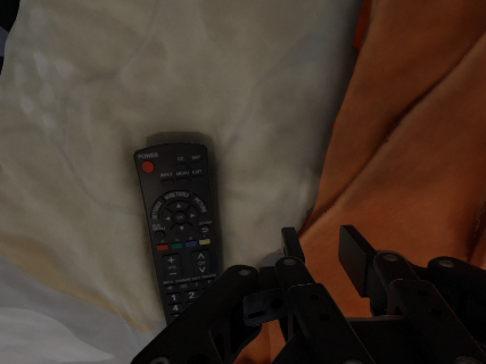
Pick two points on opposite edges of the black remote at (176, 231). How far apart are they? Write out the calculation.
Actual size ≈ 4.8 cm
Endpoints: (150, 237), (213, 225)
Apparent size = √((213 - 150)² + (237 - 225)²) = 64 px
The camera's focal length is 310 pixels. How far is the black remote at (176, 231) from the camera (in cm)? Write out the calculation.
Distance = focal length × actual size / apparent size = 310 × 4.8 / 64 = 23.2 cm
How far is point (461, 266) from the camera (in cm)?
11.3
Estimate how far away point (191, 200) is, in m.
0.221
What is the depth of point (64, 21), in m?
0.193
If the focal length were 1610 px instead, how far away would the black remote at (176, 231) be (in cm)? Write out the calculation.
Distance = focal length × actual size / apparent size = 1610 × 4.8 / 64 = 120.8 cm
